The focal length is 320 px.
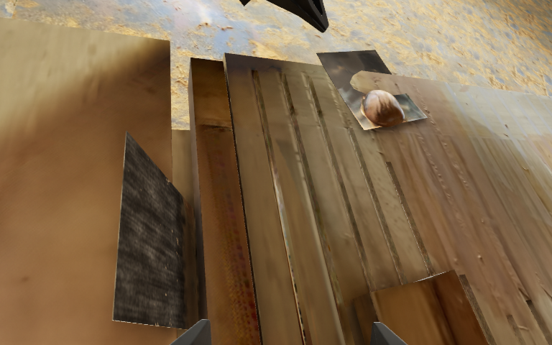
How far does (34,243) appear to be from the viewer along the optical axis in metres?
0.19

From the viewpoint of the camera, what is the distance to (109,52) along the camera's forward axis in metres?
0.28

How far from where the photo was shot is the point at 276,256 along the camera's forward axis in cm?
22.8

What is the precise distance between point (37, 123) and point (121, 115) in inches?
2.18

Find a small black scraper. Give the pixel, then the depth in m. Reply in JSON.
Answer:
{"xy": [141, 269], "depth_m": 0.155}

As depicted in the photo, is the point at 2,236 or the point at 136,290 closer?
the point at 136,290

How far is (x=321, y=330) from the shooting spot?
21.0 centimetres

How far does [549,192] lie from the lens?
0.36 meters

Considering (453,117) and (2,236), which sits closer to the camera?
(2,236)

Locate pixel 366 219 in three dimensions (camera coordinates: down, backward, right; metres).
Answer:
(0.040, -0.268, 0.076)

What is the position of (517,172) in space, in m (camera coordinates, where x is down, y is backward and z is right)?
(0.000, -0.365, 0.277)

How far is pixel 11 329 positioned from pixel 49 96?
6.38 inches

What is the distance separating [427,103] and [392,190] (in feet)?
0.50

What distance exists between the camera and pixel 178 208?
22.9 cm

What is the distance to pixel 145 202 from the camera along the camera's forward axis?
17.6 cm

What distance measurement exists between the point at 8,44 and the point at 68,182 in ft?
0.45

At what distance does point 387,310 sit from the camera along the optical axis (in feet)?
0.68
